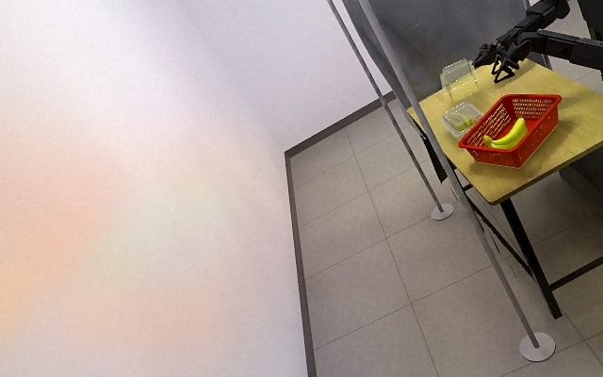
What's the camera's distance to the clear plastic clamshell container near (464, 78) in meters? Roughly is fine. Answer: It's about 2.3 m away.
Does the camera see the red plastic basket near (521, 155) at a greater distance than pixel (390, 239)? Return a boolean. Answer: false
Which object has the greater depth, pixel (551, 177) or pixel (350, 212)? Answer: My answer is pixel (350, 212).
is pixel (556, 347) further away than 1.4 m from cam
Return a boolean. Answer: true
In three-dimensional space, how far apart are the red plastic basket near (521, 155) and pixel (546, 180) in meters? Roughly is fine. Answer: Straight line: 1.1 m.
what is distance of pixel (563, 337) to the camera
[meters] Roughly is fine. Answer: Looks like 2.2 m.
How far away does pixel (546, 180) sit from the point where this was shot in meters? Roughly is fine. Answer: Close to 2.9 m.
